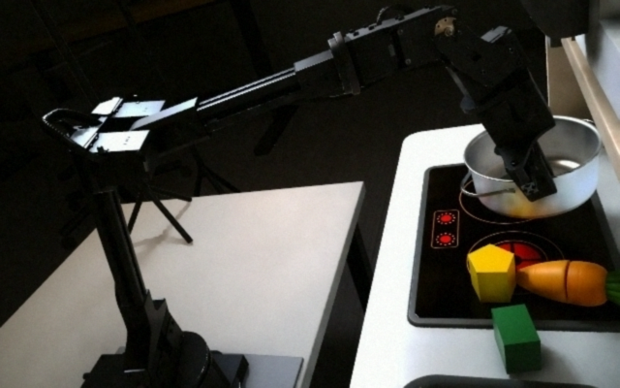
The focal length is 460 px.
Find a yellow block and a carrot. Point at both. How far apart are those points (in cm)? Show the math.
Yellow block: pixel (496, 265), depth ≈ 41.3 cm
Carrot: pixel (542, 274), depth ≈ 40.3 cm
Offset in the image plane ≈ 3.7 cm
Depth offset = 41.3 - 40.3 = 1.0 cm
Total distance = √(offset in the image plane² + depth offset²) = √(3.7² + 1.0²) = 3.8 cm
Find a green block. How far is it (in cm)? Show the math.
Position in the image: (511, 321)
Opposite edges: (512, 305), (522, 372)
Apparent span = √((522 - 512)² + (372 - 305)²) = 68 px
True span ≈ 5.2 cm
Distance = focal length · true span / apparent span = 460 · 5.2 / 68 = 35.2 cm
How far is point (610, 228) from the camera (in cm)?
46.7
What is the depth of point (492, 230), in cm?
50.9
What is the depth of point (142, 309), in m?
0.458
